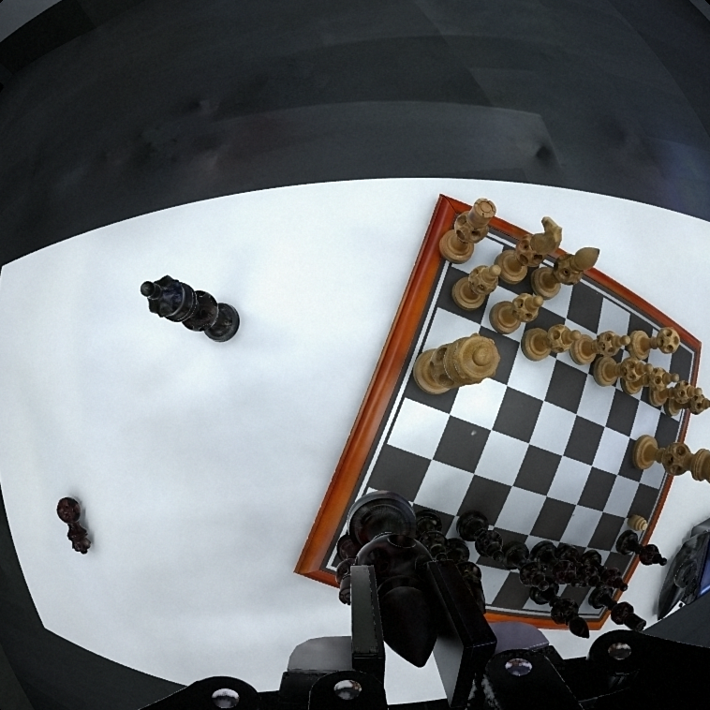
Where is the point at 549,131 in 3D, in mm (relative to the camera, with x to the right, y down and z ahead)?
(834, -958, 1095)

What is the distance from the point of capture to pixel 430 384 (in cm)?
25.8

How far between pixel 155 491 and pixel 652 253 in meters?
0.613

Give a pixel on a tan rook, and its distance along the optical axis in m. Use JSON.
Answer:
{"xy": [456, 253], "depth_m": 0.267}

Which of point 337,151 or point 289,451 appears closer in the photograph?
point 289,451

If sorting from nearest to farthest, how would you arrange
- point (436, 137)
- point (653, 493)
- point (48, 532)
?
point (653, 493) < point (48, 532) < point (436, 137)

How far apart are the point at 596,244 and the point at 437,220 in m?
0.187

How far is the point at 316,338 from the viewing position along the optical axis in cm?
29.3

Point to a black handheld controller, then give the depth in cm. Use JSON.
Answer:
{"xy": [690, 553], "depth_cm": 23.0}

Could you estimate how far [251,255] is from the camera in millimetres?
302

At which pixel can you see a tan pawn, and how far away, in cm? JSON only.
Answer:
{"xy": [687, 391], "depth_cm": 21.0}

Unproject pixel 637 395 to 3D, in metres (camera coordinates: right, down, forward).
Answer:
(0.282, 0.040, 0.262)

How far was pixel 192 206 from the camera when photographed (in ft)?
1.014

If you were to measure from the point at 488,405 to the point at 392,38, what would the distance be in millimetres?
1809

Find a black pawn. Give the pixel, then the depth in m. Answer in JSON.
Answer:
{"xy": [544, 551], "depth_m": 0.241}

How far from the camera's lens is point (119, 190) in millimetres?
1118

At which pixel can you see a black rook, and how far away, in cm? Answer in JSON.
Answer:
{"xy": [631, 620], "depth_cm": 17.6}

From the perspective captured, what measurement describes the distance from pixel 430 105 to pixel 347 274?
1279 mm

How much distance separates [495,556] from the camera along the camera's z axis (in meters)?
0.191

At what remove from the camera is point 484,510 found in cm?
25.8

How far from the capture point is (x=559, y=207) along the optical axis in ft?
0.983

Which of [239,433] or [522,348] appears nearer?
[522,348]
